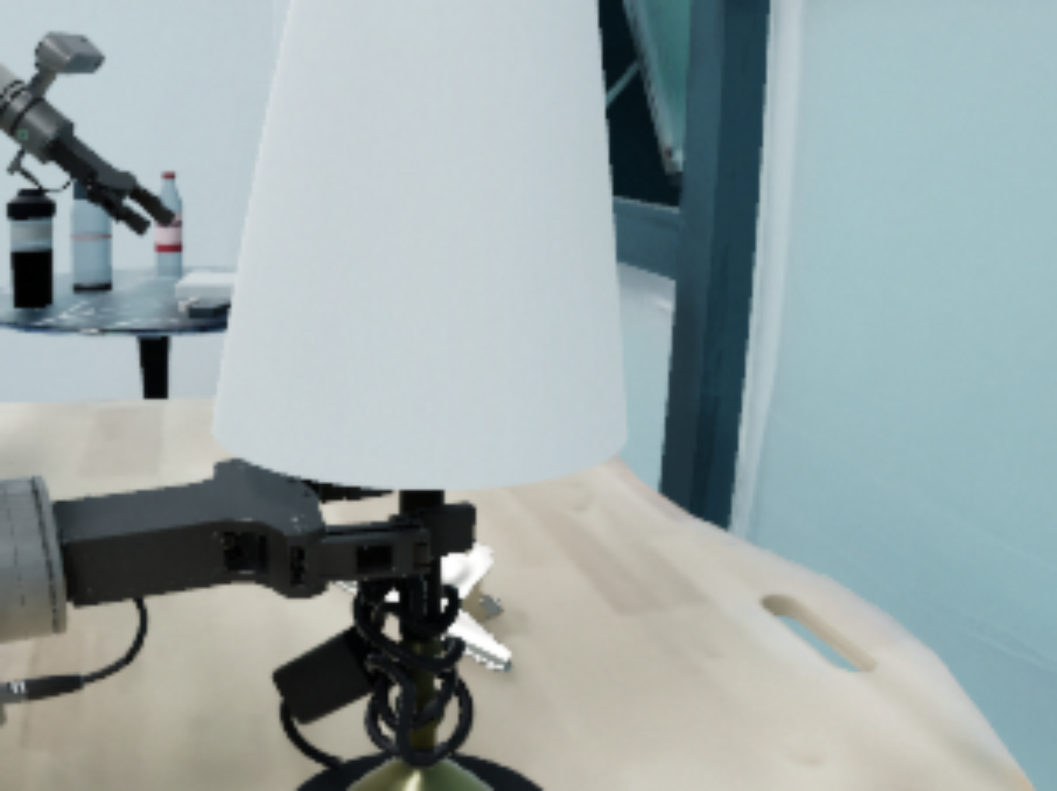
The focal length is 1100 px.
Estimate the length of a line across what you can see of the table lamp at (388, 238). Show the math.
True span ≈ 13.0 cm
Edge pixels: (241, 238), (616, 238)
Apparent span = 616 − 241 = 375 px
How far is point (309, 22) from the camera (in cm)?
35.4
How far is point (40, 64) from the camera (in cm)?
105.8
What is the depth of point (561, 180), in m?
0.359
